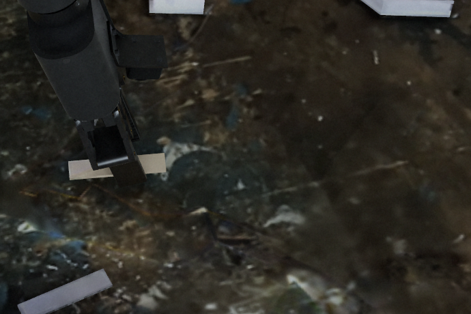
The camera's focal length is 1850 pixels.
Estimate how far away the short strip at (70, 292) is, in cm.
135.8
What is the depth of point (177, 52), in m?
1.468
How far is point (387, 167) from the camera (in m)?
1.419
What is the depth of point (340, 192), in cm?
140.4
